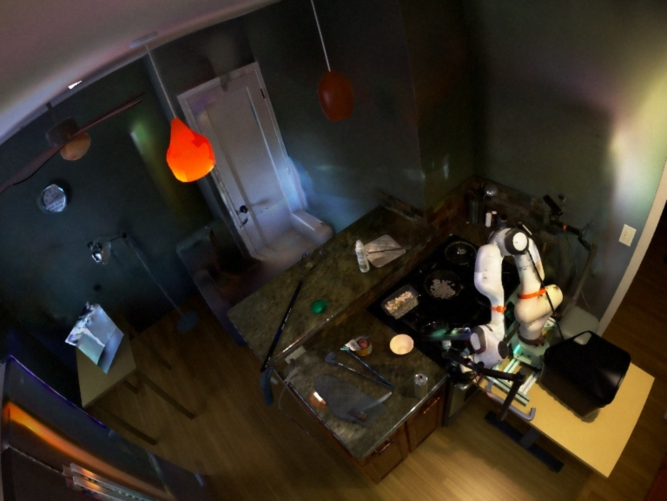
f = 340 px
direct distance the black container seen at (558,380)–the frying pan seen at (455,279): 2.5ft
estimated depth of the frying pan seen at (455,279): 5.7ft
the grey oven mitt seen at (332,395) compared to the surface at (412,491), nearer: The grey oven mitt seen at (332,395)
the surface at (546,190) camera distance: 5.5ft
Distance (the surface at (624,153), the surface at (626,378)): 3.6ft
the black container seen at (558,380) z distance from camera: 4.0ft
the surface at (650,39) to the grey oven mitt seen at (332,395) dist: 7.0ft
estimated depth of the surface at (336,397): 4.8ft
